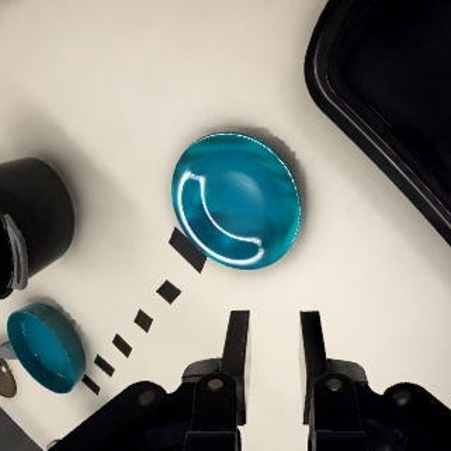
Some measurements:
1. What's the range from the camera to the black baking tray at (406, 83) in centimeters?
23.4 centimeters
2. Where is the teal frying pan at (54, 360) vertically relative to where my hand is pointing, in the wrist camera image in centimeters?
down by 21.9 centimeters
3. Should the end effector go left or right so it's aligned with the black baking tray at (406, 83)?
right
4. how far left right up down to get on the shiny teal disc at (217, 173)
I need it in centimeters.
left by 4.0 centimeters, then up by 1.9 centimeters
5. Robot self-check: advance 61 centimeters in gripper direction; still short of the teal frying pan at (54, 360)?
no
6. In the gripper frame, how far must I translate up or down so I'm aligned with the black baking tray at (406, 83) in centimeters?
up by 8.9 centimeters
7. Which way should I jog the tool to line it up with the teal frying pan at (54, 360), left or right?
left
